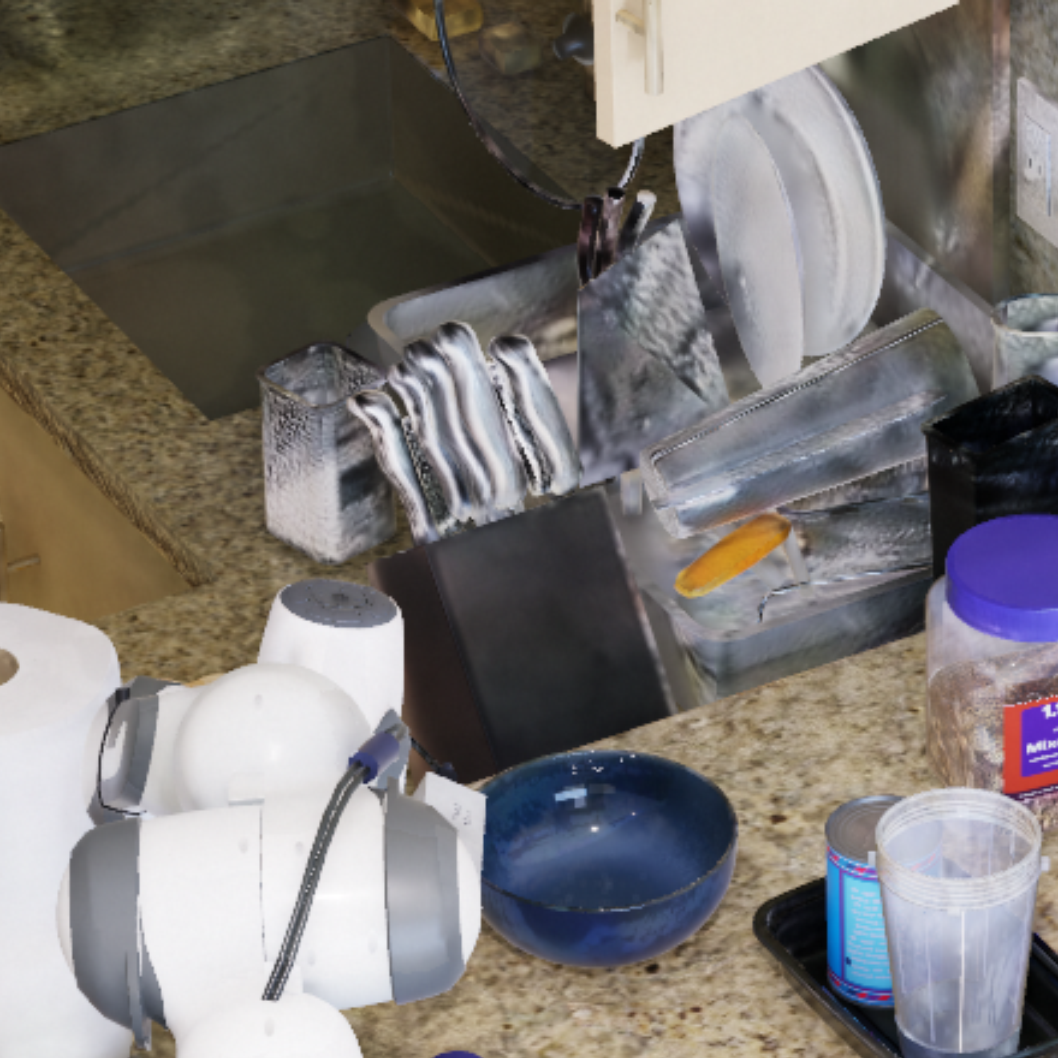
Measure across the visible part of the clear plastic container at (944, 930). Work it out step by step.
Actual size ≈ 9.1 cm
Edges: (886, 940), (1033, 915)
Size in the image = √((1033 − 886)² + (940 − 915)²) = 149 px
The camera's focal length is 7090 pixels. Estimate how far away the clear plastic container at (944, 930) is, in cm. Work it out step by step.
Distance = focal length × actual size ÷ size in the image = 7090 × 9.1 ÷ 149 = 433.0 cm
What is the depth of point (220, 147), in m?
5.717
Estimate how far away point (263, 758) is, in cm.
371.8
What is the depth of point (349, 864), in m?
3.650
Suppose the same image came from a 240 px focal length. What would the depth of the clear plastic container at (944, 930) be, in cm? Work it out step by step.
Distance = focal length × actual size ÷ size in the image = 240 × 9.1 ÷ 149 = 14.7 cm
